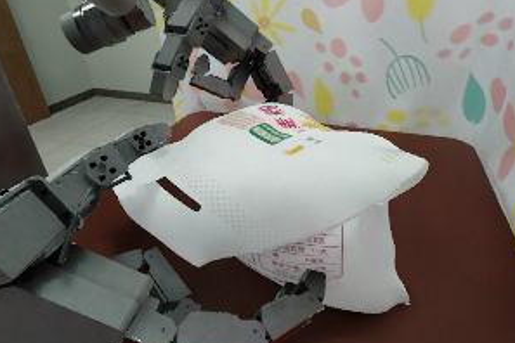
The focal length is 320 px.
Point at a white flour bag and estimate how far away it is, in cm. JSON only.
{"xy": [273, 168], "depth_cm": 23.9}
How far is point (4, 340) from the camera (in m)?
0.19
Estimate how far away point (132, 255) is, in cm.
26.3
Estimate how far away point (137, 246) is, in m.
0.40
